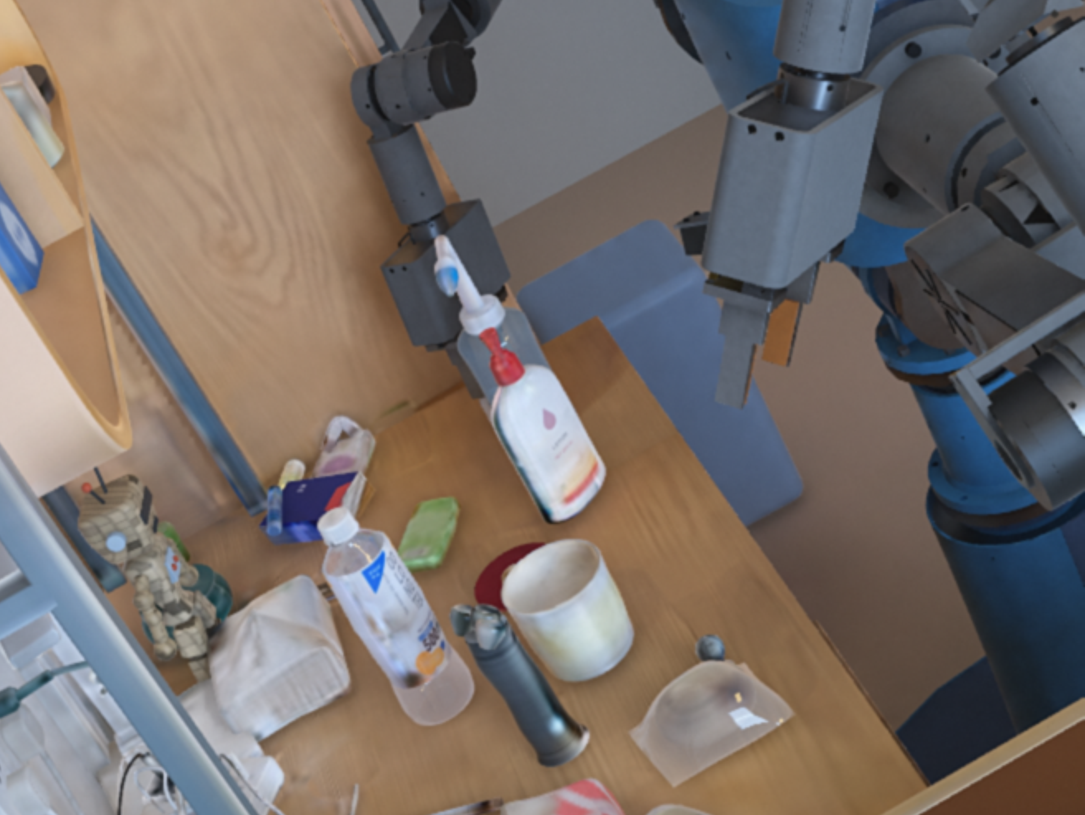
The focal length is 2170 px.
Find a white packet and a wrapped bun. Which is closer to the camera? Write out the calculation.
White packet: at (274, 673), depth: about 183.8 cm
Wrapped bun: at (722, 718), depth: about 157.5 cm
Comparison: 157.5 < 183.8
Answer: wrapped bun
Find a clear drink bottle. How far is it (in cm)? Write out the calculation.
Position in the image: (413, 645)
Edge pixels: (366, 646), (430, 607)
Size in the image = sqrt((430 - 366)^2 + (646 - 607)^2) = 75 px
Real size: about 6.0 cm
Distance from the camera = focal length * real size / size in the image = 2170 * 6.0 / 75 = 173.6 cm
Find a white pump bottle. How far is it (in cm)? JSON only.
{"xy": [529, 425], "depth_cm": 187.6}
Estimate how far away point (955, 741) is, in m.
2.178
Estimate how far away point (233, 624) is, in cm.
191.5
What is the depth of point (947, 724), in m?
2.202
